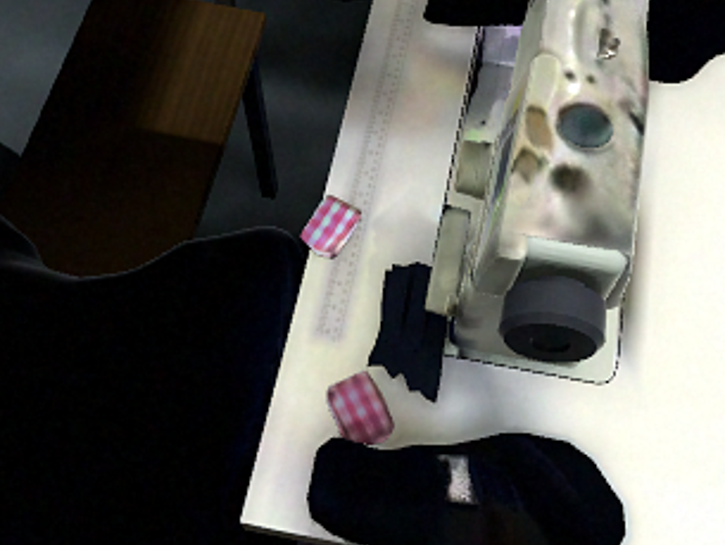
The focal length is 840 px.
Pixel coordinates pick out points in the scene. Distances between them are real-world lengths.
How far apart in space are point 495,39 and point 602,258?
444 mm

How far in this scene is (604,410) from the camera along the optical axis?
738 millimetres

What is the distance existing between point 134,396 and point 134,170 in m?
0.52

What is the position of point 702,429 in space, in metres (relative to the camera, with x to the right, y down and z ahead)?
(0.304, 0.140, 0.730)

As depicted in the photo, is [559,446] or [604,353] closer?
[559,446]

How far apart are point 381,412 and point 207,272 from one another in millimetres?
233

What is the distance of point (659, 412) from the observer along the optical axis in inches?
29.01

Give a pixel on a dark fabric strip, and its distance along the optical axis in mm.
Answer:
(398, 293), 783 mm

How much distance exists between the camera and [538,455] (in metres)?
0.69

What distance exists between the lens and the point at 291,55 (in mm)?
1913

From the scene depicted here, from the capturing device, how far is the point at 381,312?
776 millimetres

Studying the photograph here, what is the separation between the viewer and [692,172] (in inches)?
33.73

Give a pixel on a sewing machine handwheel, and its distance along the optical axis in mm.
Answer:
(538,331), 562 mm

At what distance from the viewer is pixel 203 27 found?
133.9cm

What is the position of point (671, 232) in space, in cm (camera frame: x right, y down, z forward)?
(30.6, -3.9, 82.4)

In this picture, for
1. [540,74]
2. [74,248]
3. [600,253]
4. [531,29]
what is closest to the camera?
[600,253]

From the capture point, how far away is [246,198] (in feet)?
5.71

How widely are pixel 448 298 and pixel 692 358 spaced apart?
0.797 ft

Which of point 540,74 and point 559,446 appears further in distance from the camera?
point 559,446
